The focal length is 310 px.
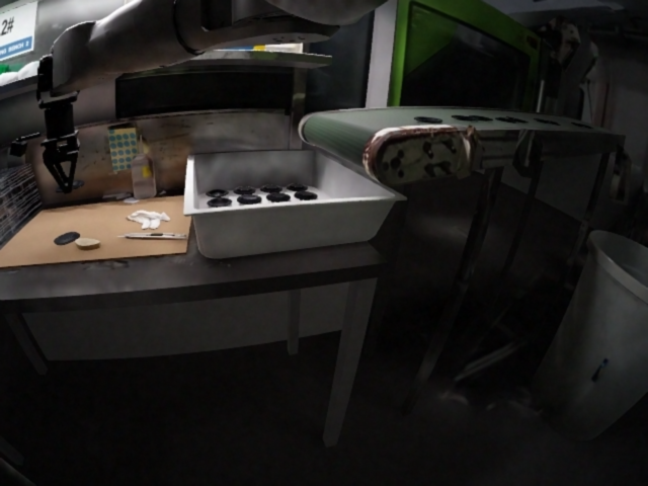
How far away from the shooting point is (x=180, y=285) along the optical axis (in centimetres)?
43.4

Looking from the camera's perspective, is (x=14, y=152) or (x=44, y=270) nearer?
(x=14, y=152)

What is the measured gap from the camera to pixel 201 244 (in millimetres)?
481

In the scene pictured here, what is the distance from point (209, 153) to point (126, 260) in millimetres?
427

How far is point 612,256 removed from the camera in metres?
0.962

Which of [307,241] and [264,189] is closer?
[307,241]

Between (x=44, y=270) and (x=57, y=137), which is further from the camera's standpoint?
(x=44, y=270)

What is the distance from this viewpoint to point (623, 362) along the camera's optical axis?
61.4 cm

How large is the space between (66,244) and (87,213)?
0.180 meters

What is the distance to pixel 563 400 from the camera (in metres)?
0.837

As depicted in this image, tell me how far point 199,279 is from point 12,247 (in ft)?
1.691

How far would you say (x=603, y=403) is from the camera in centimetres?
67.9

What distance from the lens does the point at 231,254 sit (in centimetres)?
51.1

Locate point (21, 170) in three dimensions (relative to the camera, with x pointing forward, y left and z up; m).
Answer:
(0.549, 0.853, 0.204)

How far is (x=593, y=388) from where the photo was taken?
71.4 centimetres

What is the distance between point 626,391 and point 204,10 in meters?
1.461

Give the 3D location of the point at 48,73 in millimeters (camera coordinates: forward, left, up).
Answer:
(302, 452, 278)
